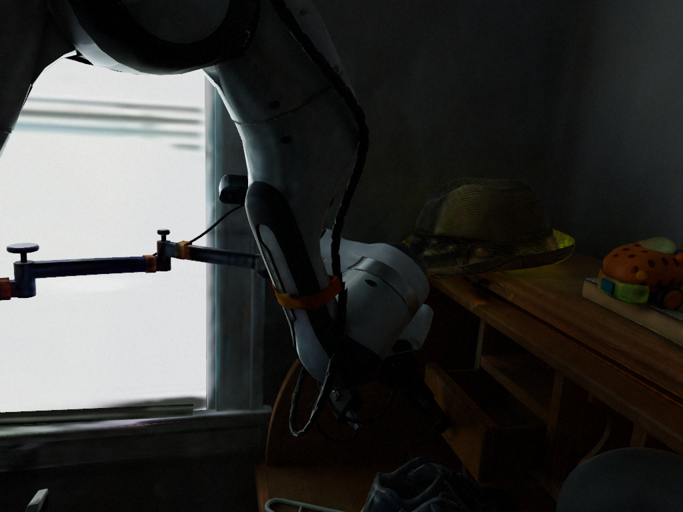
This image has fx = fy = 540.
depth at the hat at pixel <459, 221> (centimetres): 83
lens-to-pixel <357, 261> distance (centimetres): 62
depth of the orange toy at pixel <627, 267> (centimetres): 56
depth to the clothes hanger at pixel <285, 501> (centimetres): 89
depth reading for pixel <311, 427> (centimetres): 58
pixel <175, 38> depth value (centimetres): 32
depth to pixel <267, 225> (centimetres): 48
